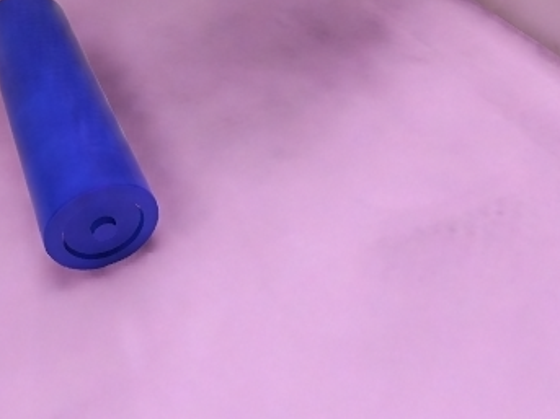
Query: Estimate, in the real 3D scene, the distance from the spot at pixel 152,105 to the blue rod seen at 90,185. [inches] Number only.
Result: 1.3
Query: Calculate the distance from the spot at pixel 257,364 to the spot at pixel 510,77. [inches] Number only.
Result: 2.6
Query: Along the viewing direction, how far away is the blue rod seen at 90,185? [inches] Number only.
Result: 2.4
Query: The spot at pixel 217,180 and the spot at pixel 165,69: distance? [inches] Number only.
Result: 1.1
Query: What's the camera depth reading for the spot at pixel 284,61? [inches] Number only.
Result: 3.9
